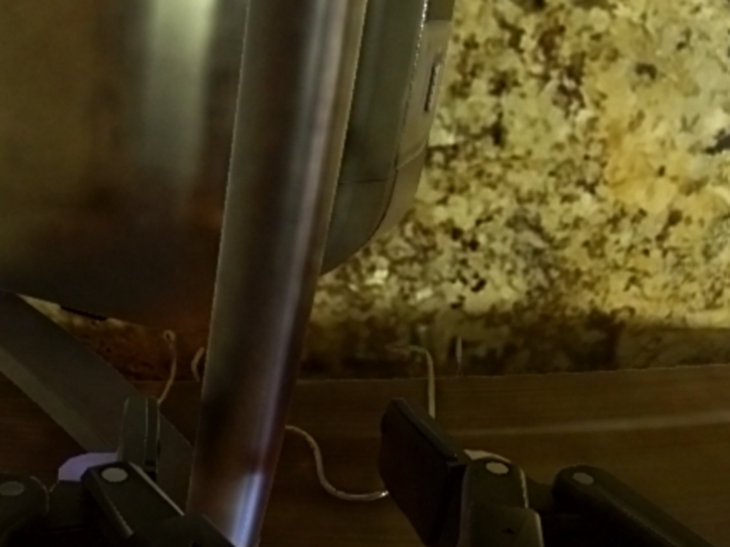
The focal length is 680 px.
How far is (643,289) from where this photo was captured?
332mm

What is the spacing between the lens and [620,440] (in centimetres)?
28.2

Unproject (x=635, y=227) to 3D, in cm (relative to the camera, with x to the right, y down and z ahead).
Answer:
(13.5, -2.3, 31.9)

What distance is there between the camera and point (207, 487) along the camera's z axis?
5.84 inches

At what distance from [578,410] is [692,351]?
0.09 meters

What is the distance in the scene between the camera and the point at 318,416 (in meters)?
0.32

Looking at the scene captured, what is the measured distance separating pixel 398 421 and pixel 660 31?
226mm

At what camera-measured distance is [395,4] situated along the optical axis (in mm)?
215

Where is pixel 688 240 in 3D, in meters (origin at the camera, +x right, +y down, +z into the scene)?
(0.165, -0.017, 0.318)

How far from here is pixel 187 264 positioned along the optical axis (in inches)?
7.90

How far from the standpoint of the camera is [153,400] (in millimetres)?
146

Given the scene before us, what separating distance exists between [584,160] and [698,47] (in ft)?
0.26

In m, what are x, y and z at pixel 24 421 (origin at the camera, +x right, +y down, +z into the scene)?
(-0.187, 0.084, 0.336)

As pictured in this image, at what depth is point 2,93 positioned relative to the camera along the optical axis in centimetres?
16.3

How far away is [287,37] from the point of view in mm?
105

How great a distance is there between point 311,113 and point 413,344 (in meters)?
0.26

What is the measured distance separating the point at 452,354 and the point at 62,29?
262mm
